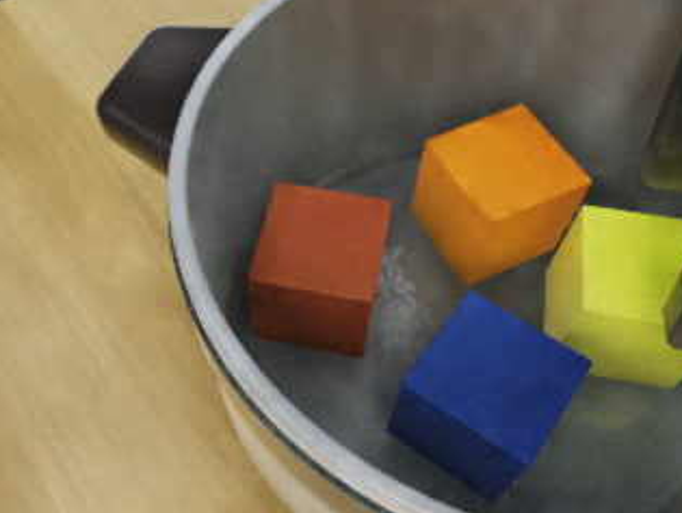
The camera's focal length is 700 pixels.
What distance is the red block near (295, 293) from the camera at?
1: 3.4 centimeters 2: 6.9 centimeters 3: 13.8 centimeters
3
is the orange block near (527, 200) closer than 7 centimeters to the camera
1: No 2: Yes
1
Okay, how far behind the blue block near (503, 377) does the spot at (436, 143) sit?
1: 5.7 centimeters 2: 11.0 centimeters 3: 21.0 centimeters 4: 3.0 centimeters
4
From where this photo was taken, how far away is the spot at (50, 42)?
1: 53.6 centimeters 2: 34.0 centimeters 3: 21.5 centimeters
3
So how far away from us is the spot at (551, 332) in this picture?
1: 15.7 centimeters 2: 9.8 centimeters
1
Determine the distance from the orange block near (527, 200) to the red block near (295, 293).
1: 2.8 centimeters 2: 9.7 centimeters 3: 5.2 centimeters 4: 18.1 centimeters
3
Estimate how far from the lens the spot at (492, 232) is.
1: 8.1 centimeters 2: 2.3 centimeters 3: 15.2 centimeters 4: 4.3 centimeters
3
